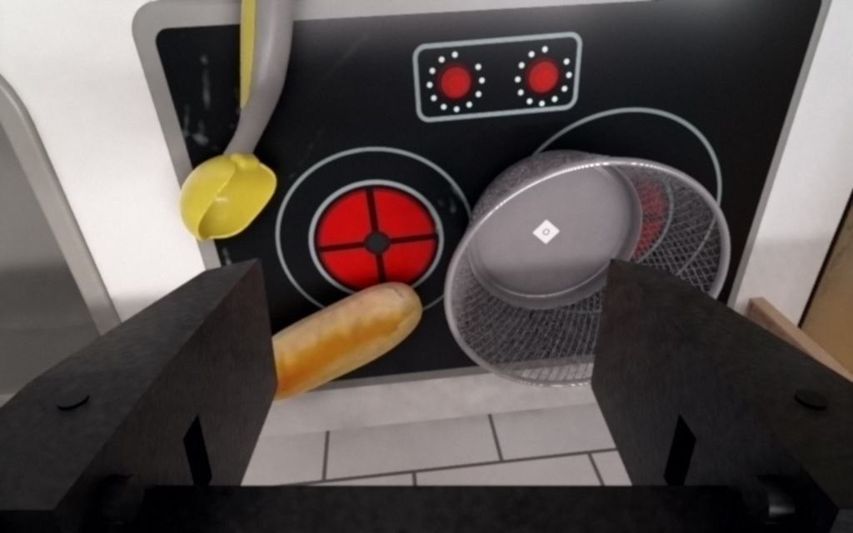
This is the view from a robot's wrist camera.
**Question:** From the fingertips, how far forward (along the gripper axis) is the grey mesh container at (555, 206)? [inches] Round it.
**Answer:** About 7 inches, forward only.

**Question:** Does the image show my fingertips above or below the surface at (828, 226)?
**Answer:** In the image, the fingertips are below the surface at (828, 226).

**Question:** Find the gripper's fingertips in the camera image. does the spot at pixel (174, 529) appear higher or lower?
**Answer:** The spot at pixel (174, 529) is lower in the camera image.

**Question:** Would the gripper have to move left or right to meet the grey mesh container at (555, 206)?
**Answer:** Pretty sure it's right.

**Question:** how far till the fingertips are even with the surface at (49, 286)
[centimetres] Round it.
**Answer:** Close to 21 centimetres.

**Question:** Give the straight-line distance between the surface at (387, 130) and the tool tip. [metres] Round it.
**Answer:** Distance is 0.17 metres.

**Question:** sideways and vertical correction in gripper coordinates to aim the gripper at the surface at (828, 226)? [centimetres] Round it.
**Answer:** Go 23 centimetres right and 5 centimetres down.

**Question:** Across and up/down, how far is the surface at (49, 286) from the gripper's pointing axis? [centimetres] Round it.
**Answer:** Shift 24 centimetres left and 10 centimetres down.

